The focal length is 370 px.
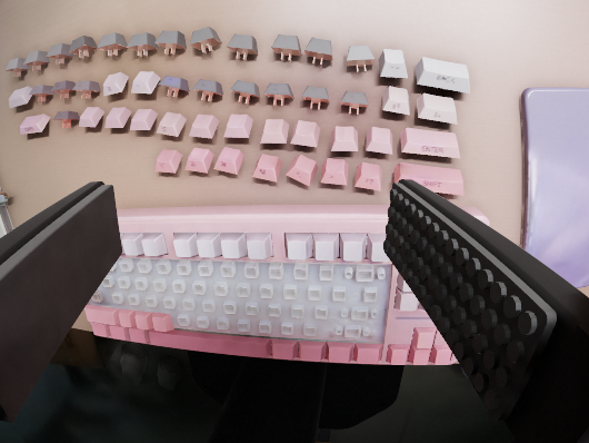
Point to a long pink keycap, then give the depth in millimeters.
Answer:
(93, 316), 317 millimeters

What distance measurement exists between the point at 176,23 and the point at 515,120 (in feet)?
0.851

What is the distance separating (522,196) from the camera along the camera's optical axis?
0.251 metres

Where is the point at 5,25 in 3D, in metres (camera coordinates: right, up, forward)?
(-0.279, 0.206, 0.254)

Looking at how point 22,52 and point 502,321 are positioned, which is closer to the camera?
point 502,321

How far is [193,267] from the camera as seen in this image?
0.290m

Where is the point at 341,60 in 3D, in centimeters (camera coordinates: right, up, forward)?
(3.5, 11.1, 24.1)

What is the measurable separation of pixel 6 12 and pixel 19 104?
107mm

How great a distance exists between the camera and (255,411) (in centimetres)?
45.9

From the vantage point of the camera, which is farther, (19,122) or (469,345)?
(19,122)

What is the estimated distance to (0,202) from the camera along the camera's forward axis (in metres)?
0.313

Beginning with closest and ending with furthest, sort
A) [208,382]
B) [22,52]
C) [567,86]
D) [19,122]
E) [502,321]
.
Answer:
[502,321]
[567,86]
[22,52]
[19,122]
[208,382]

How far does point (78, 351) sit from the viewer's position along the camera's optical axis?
1.124 meters

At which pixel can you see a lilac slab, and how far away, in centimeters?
[570, 111], 21.4 centimeters

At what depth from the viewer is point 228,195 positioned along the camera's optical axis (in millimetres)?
287

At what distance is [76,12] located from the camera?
247 mm

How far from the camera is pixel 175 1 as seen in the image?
9.37 inches

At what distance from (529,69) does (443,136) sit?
0.292 feet

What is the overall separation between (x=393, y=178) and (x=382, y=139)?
3.4 centimetres
